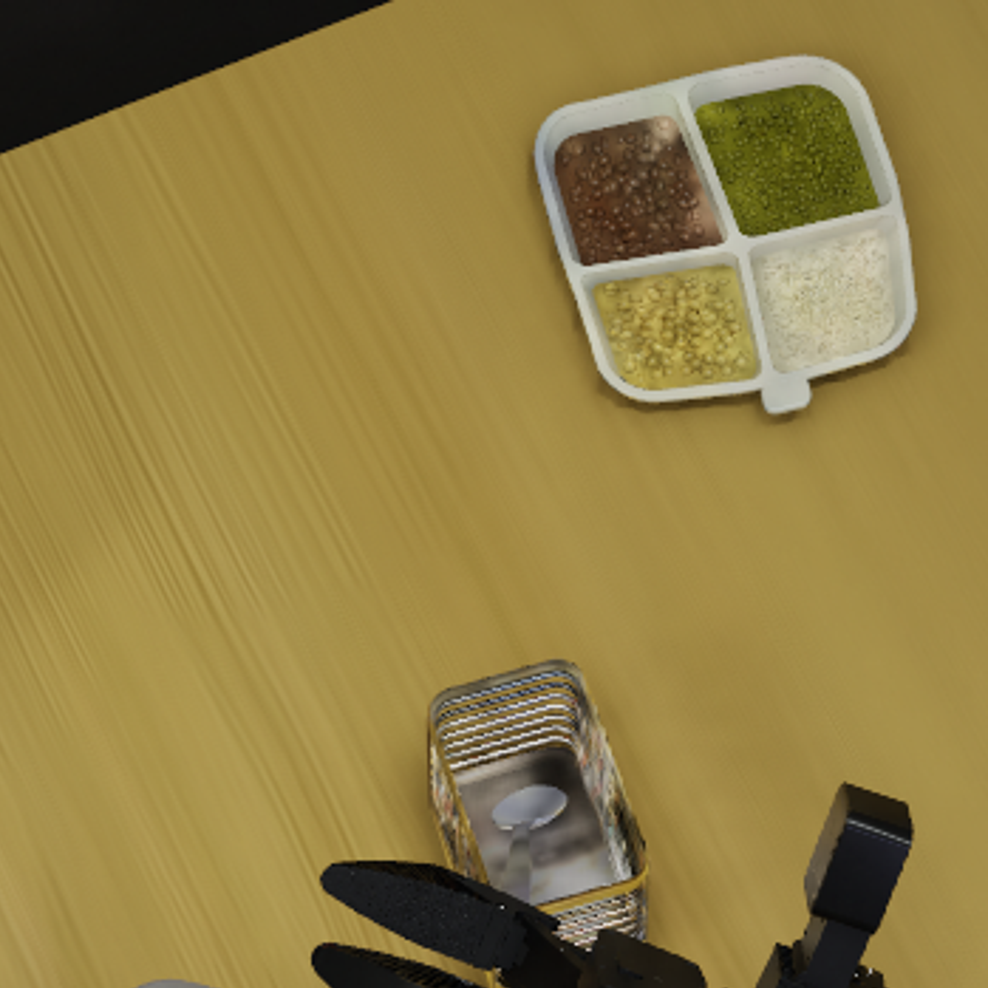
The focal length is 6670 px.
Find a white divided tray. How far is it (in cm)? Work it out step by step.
Position in the image: (743, 219)
Opposite edges: (569, 284), (902, 204)
Apparent size = √((902 − 569)² + (284 − 204)²) = 342 px
Real size ≈ 16.3 cm
Distance = focal length × real size / apparent size = 6670 × 16.3 / 342 = 317.9 cm
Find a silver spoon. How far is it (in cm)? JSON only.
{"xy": [547, 799], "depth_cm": 299.6}
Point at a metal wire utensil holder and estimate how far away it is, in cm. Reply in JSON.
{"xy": [610, 890], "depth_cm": 288.2}
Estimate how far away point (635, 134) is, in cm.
315.5
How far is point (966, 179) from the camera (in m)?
3.168
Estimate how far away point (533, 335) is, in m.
3.125
